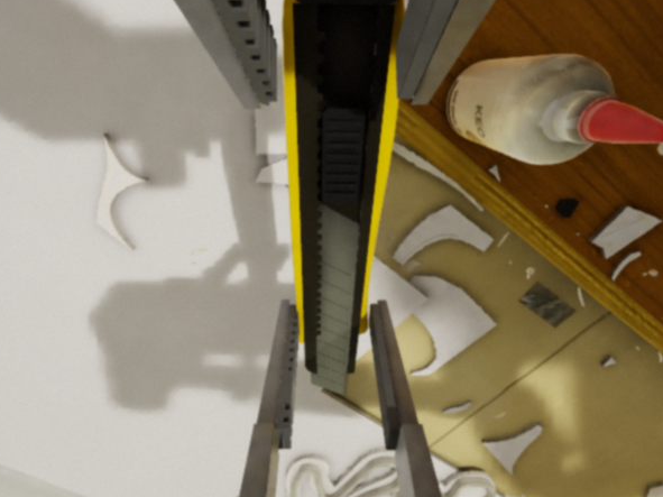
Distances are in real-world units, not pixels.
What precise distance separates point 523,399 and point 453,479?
134 mm

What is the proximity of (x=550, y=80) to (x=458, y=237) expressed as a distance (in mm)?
153

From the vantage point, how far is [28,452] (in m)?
0.422

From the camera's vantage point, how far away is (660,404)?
40.2 cm

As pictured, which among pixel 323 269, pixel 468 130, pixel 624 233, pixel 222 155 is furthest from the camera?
pixel 624 233

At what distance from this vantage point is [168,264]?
0.315m

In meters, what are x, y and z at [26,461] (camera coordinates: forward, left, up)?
(0.429, 0.370, -0.259)

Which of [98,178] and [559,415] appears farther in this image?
[559,415]

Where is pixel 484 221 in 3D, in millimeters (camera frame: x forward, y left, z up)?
(309, -128, 22)

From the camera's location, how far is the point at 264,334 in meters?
0.346

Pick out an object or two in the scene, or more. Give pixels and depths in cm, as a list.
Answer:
- white glue bottle (518, 90): 18.0 cm
- white curved foam scrap (468, 231): 30.7 cm
- yellow utility knife (335, 47): 9.0 cm
- small red plastic cap (602, 118): 14.9 cm

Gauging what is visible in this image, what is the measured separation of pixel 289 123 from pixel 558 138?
14.6 centimetres

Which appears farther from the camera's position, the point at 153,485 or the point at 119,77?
the point at 153,485

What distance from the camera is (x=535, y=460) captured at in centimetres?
44.1

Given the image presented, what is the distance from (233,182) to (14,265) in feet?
0.714

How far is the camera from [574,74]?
169mm

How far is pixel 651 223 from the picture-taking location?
0.303 meters

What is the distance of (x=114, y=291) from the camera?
1.074ft
